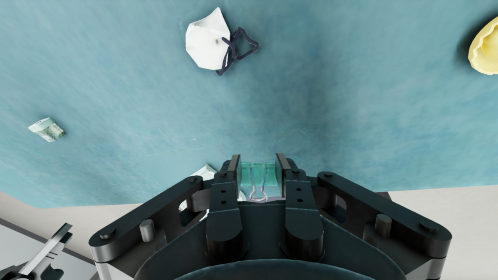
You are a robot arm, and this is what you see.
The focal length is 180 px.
<question>How far past the fingertips, in the pointing direction, is the small container seen at (x=50, y=132)?</question>
<answer>Estimated 12.3 cm.</answer>
<question>Move the jaws to point at the small container seen at (x=50, y=132): how far each way?</question>
<answer>Correction is 32.2 cm to the left and 0.1 cm up.</answer>
